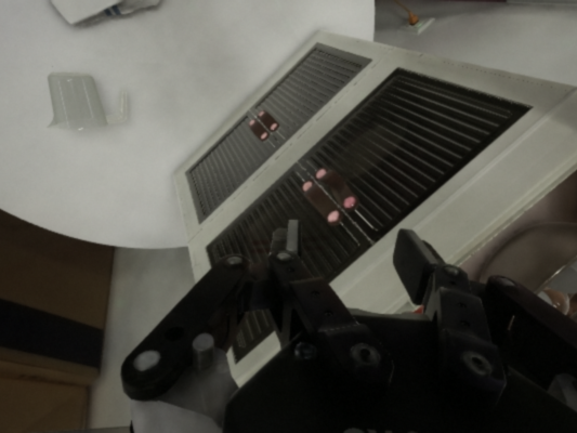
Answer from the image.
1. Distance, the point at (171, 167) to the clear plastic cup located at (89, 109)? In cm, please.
About 20.4 cm
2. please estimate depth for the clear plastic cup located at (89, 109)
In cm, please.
About 54.5 cm
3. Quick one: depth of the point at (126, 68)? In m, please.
About 0.589 m
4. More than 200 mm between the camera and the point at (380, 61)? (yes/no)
Yes
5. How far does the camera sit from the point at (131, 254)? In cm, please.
About 136.9 cm
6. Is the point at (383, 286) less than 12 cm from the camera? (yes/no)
No
